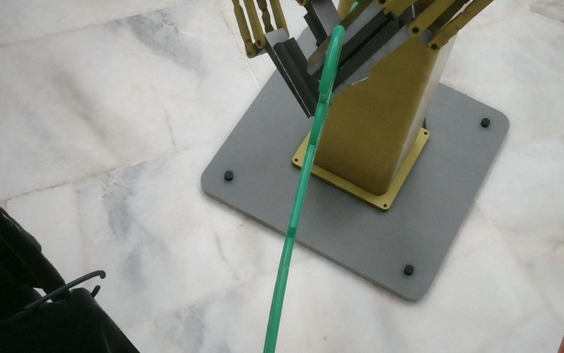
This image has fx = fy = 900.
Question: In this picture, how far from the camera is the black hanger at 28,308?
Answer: Around 2.4 feet.

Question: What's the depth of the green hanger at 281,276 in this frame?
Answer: Around 1.9 feet.

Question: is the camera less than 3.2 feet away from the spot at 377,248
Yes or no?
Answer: No.

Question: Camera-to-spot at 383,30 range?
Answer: Around 2.0 feet.

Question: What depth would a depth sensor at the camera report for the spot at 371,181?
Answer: Around 5.2 feet.

